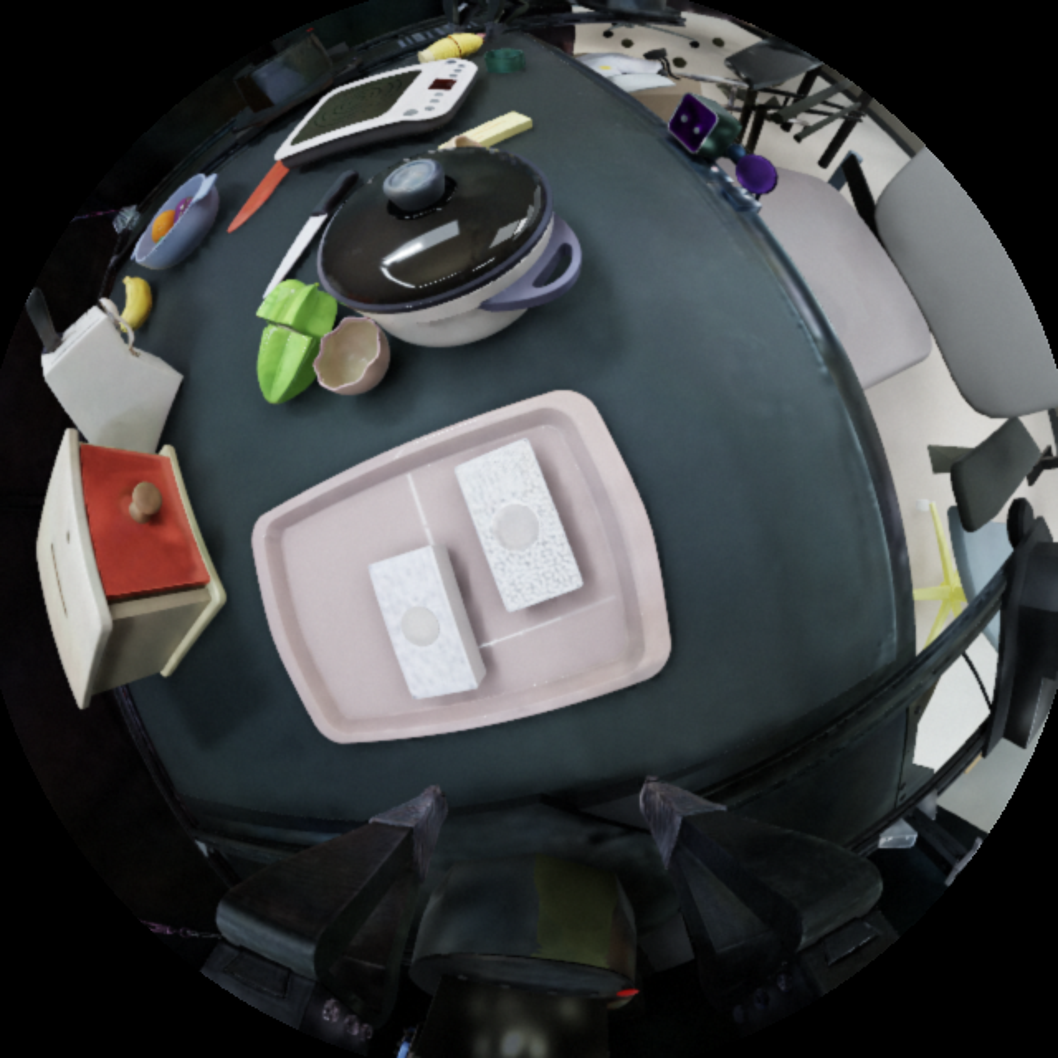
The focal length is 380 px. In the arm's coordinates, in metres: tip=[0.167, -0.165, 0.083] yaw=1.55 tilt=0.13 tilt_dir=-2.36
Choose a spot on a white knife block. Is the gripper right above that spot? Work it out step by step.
White knife block: at (134, 394)
Where the gripper would land: (553, 696)
Offset right in the image ≈ -0.321 m
Offset up in the image ≈ 0.191 m
Image right, in the arm's axes = (cos(yaw), sin(yaw)) = (cos(1.55), sin(1.55)) = (0.021, 1.000)
Image up, in the arm's axes = (-sin(yaw), cos(yaw)) = (-1.000, 0.021)
Move = offset right × image right + offset up × image up = -0.321 × (0.021, 1.000) + 0.191 × (-1.000, 0.021) = (-0.198, -0.317) m
Goal = tip + move = (0.167, -0.165) + (-0.198, -0.317) = (-0.031, -0.482) m
Distance to move = √((-0.198)² + (-0.317)²) = 0.374 m
Lined up (within 0.02 m)? 0.374 ≥ 0.02, so no
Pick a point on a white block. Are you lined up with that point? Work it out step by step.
White block: at (420, 625)
Where the gripper would land: (553, 696)
Offset right in the image ≈ -0.063 m
Offset up in the image ≈ 0.038 m
Image right, in the arm's axes = (cos(yaw), sin(yaw)) = (cos(1.55), sin(1.55)) = (0.021, 1.000)
Image up, in the arm's axes = (-sin(yaw), cos(yaw)) = (-1.000, 0.021)
Move = offset right × image right + offset up × image up = -0.063 × (0.021, 1.000) + 0.038 × (-1.000, 0.021) = (-0.039, -0.062) m
Goal = tip + move = (0.167, -0.165) + (-0.039, -0.062) = (0.128, -0.227) m
Distance to move = √((-0.039)² + (-0.062)²) = 0.073 m
Lined up (within 0.02 m)? 0.073 ≥ 0.02, so no
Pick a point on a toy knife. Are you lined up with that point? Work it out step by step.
Toy knife: at (324, 207)
Where the gripper would land: (553, 696)
Offset right in the image ≈ -0.171 m
Offset up in the image ≈ 0.334 m
Image right, in the arm's axes = (cos(yaw), sin(yaw)) = (cos(1.55), sin(1.55)) = (0.021, 1.000)
Image up, in the arm's axes = (-sin(yaw), cos(yaw)) = (-1.000, 0.021)
Move = offset right × image right + offset up × image up = -0.171 × (0.021, 1.000) + 0.334 × (-1.000, 0.021) = (-0.338, -0.164) m
Goal = tip + move = (0.167, -0.165) + (-0.338, -0.164) = (-0.171, -0.329) m
Distance to move = √((-0.338)² + (-0.164)²) = 0.376 m
Lined up (within 0.02 m)? 0.376 ≥ 0.02, so no
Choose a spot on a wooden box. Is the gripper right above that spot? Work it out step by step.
Wooden box: at (131, 595)
Where the gripper would land: (553, 696)
Offset right in the image ≈ -0.240 m
Offset up in the image ≈ 0.046 m
Image right, in the arm's axes = (cos(yaw), sin(yaw)) = (cos(1.55), sin(1.55)) = (0.021, 1.000)
Image up, in the arm's axes = (-sin(yaw), cos(yaw)) = (-1.000, 0.021)
Move = offset right × image right + offset up × image up = -0.240 × (0.021, 1.000) + 0.046 × (-1.000, 0.021) = (-0.051, -0.239) m
Goal = tip + move = (0.167, -0.165) + (-0.051, -0.239) = (0.116, -0.404) m
Distance to move = √((-0.051)² + (-0.239)²) = 0.244 m
Lined up (within 0.02 m)? 0.244 ≥ 0.02, so no
